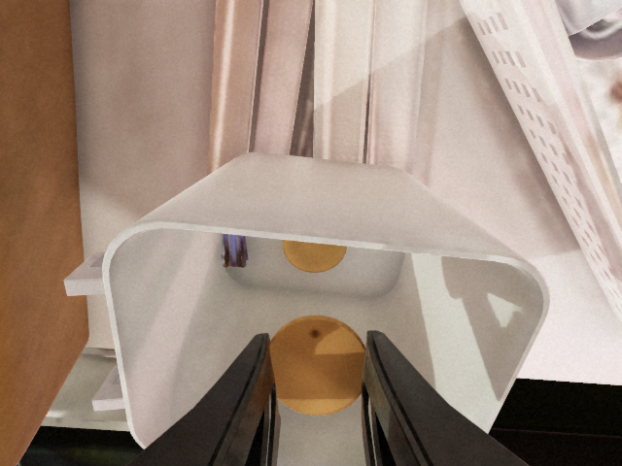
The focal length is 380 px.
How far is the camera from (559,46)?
0.294 ft

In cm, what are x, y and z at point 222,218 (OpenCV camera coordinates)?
(-1.8, -0.3, 7.6)

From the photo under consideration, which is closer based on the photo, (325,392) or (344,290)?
(325,392)

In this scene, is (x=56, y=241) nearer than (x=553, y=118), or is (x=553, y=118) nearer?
(x=553, y=118)

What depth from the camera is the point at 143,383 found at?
10.3cm

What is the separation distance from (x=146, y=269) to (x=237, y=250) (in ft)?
0.201

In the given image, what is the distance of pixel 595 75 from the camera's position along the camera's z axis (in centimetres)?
12.8

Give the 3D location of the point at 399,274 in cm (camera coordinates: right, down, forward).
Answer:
(3.9, 1.8, 16.7)

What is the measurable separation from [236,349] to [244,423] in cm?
8.4

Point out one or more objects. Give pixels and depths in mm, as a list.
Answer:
- small tassel (231,249): 153 mm

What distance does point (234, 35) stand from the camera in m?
0.131

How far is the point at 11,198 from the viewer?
10.6cm

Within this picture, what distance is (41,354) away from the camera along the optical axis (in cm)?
14.5

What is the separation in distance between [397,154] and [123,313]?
10.9 centimetres

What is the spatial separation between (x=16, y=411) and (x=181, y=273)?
8.2 cm

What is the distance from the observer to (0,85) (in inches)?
3.80

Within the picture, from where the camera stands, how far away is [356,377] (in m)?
0.097
